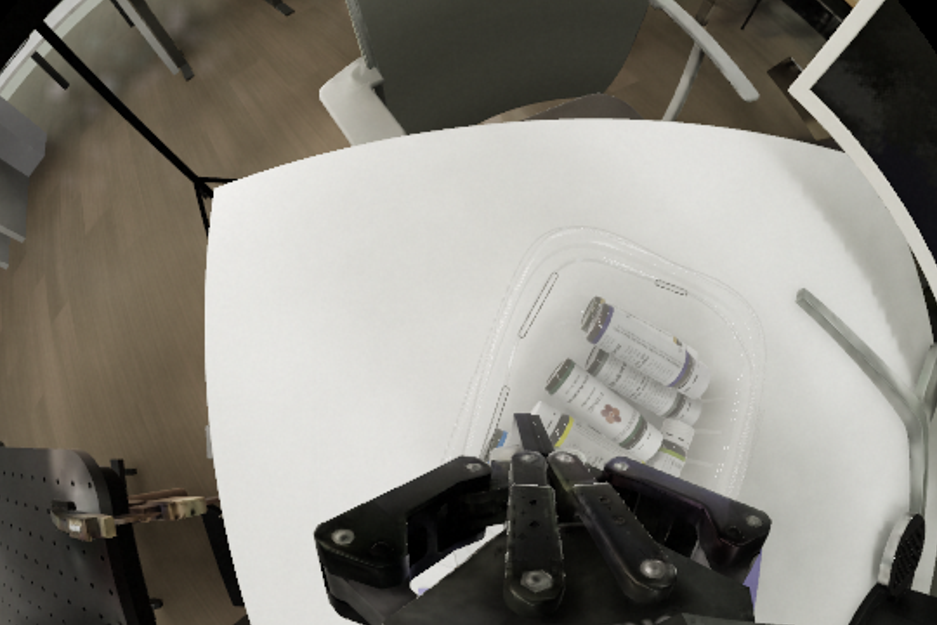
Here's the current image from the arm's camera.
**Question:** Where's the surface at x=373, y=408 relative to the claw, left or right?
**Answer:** left

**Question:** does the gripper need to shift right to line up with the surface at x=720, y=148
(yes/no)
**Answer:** Yes.

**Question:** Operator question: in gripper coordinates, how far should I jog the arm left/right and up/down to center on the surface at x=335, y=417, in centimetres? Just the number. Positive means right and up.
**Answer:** (-10.8, -2.2)

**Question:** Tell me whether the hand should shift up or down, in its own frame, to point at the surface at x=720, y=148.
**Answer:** up

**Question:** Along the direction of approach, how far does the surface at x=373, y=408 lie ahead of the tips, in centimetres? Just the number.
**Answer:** 6.6

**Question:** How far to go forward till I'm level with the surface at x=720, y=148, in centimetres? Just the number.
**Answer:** 15.5

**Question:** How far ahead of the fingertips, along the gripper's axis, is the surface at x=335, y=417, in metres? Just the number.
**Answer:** 0.063

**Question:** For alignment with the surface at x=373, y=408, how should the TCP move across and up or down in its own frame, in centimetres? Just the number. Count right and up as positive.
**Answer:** (-8.3, -1.6)

